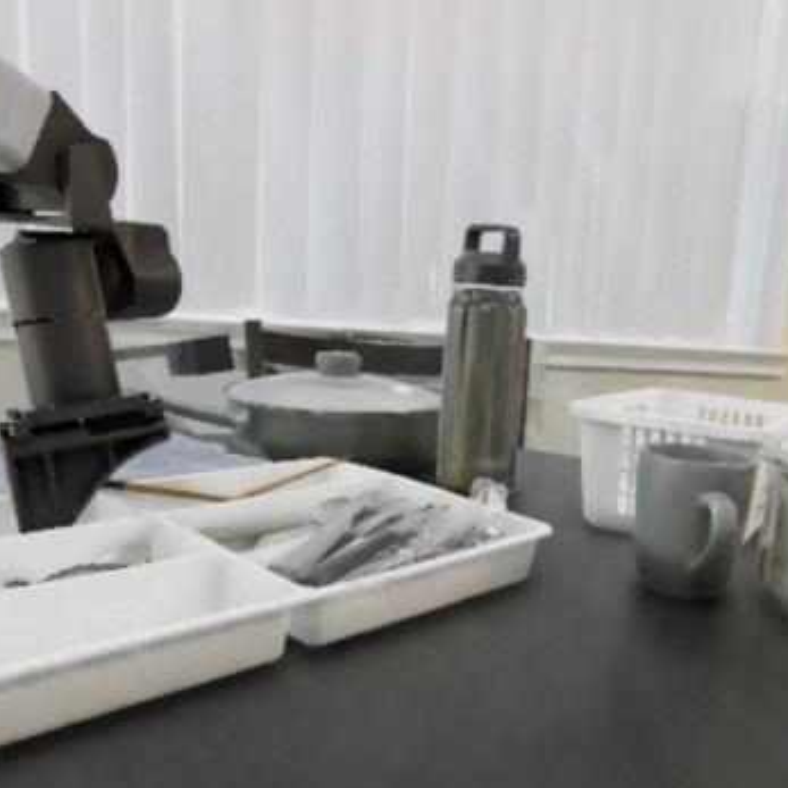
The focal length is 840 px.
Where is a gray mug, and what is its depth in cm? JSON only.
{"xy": [718, 482], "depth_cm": 59.3}
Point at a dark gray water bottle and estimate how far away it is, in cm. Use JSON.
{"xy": [496, 418], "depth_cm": 87.1}
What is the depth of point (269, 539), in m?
0.63
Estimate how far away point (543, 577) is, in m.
0.65
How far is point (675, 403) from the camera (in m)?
1.01
